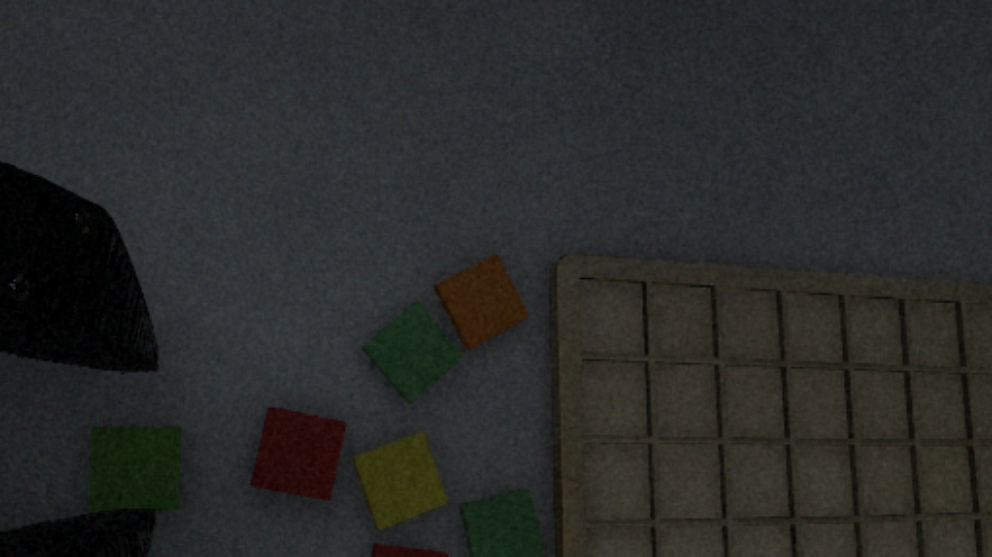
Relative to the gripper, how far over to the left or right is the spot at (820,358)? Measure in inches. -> Right 8.3 inches.
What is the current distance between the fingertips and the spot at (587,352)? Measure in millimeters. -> 153 millimeters.
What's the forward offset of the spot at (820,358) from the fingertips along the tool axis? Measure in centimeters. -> 13.2 centimeters.
